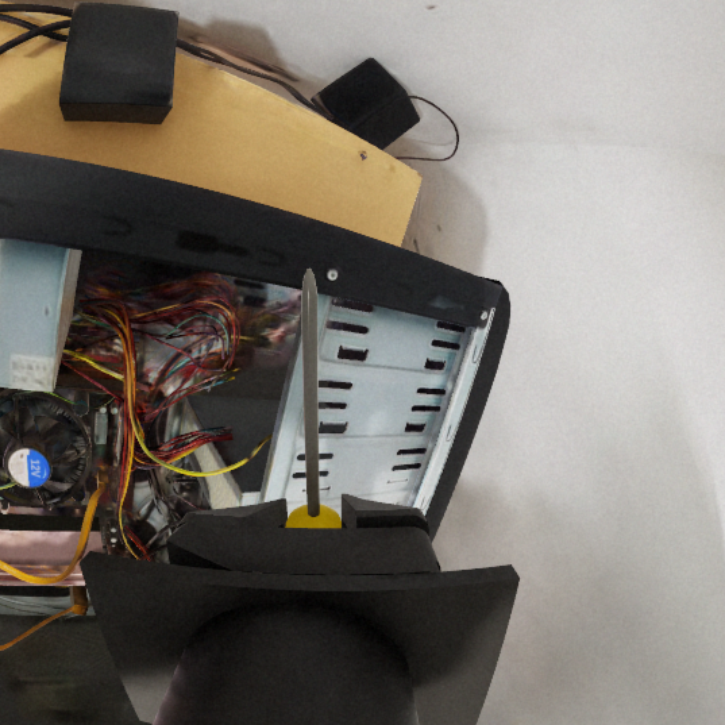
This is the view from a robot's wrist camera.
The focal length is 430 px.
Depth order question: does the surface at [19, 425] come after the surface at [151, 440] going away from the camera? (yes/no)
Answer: no
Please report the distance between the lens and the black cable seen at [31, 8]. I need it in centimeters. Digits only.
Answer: 15.8
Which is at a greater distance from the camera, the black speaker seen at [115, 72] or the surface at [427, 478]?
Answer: surface at [427, 478]
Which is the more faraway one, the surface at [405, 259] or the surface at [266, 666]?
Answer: surface at [405, 259]
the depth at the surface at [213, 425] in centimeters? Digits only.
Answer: 28.7
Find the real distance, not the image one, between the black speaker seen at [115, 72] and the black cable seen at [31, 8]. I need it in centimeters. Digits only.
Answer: 11.4
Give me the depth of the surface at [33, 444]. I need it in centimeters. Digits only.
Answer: 21.6
